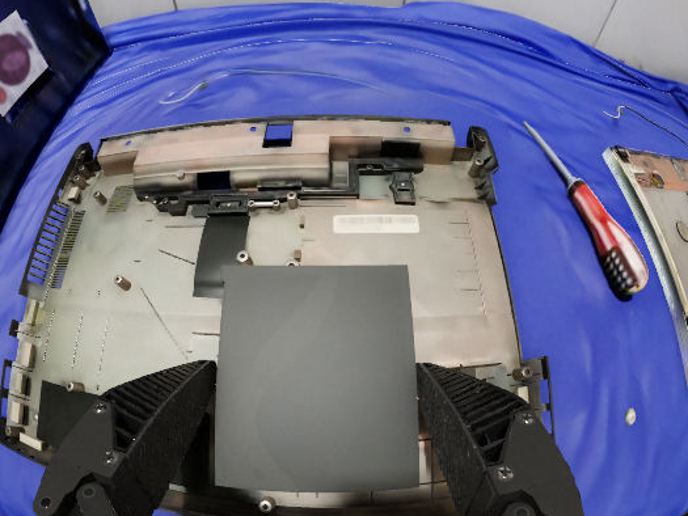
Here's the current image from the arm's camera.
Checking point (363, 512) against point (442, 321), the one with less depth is point (363, 512).
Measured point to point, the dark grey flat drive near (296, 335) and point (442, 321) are 80 mm apart.
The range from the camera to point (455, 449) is 87 mm.
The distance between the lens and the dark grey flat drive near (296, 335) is 137 mm.
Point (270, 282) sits 147 mm from the camera.
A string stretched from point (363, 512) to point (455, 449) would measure 76 mm.
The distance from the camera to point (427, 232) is 195 mm.
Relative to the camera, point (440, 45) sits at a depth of 309 mm.
